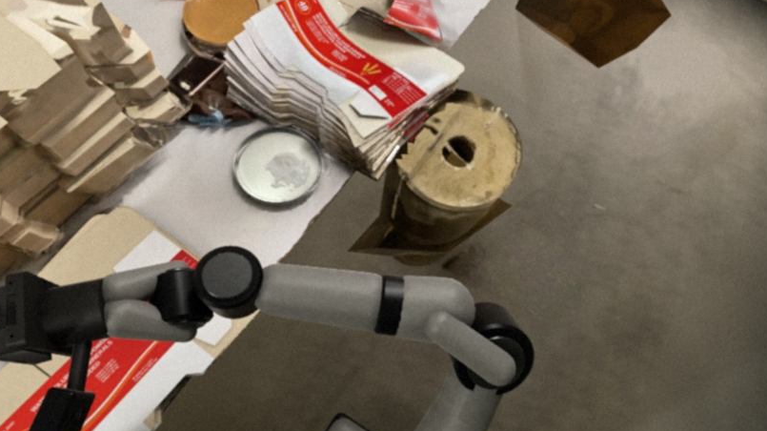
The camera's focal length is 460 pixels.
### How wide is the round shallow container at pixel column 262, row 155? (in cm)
14.8 centimetres

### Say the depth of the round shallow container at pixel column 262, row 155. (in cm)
79.4 centimetres

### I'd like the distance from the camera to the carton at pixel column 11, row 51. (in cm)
52.6 centimetres

